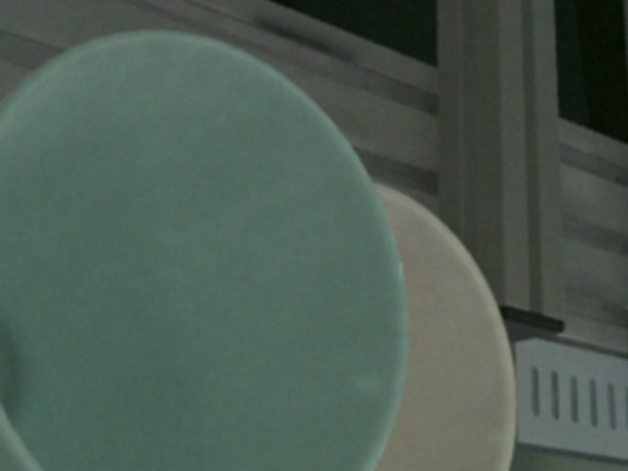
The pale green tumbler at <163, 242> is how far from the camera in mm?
The camera is 237 millimeters from the pale green tumbler at <163, 242>.
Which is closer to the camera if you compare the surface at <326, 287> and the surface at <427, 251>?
The surface at <326, 287> is in front.
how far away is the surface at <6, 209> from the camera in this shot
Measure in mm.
It's about 241 millimeters away.
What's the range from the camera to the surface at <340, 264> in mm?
It's about 210 millimeters away.
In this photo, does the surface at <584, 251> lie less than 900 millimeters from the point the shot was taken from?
Yep
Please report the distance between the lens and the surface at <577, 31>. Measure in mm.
Roughly 1868 millimeters.
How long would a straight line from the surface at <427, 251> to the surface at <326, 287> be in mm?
I'd say 105 millimeters.
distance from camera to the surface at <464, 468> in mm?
Approximately 310 millimeters.
